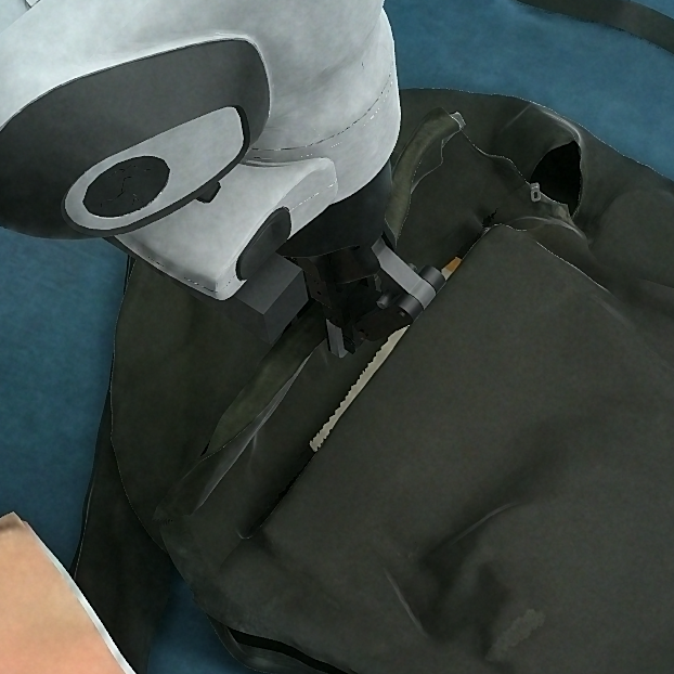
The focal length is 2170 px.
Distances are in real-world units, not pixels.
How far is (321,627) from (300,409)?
0.393 feet

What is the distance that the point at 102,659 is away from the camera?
1093mm

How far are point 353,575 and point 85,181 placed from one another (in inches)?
15.21

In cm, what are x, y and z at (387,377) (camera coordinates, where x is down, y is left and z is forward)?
(2.1, -2.6, 113.3)

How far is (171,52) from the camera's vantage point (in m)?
0.739

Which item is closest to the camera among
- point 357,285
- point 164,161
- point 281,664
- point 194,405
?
point 164,161

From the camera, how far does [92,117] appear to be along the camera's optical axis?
2.398ft

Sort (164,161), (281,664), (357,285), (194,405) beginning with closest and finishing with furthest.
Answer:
(164,161) < (357,285) < (281,664) < (194,405)

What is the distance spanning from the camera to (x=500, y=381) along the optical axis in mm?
1146

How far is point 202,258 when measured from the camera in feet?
2.722

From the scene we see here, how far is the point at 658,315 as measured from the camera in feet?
3.882

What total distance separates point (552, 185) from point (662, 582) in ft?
0.885

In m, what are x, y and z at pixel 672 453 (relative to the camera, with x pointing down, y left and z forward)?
(0.061, -0.176, 1.134)

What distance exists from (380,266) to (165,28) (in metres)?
0.222

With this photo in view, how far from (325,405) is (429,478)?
6.8 centimetres

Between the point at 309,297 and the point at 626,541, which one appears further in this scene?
the point at 626,541

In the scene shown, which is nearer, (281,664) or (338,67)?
(338,67)

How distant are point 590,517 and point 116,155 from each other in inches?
17.47

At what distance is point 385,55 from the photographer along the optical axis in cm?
82.8

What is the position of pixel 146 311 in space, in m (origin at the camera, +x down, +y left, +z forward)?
(-0.014, 0.104, 1.189)

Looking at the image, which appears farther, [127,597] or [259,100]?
[127,597]

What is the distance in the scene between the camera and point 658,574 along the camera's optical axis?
43.23 inches

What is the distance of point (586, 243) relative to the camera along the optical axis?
119.6 centimetres
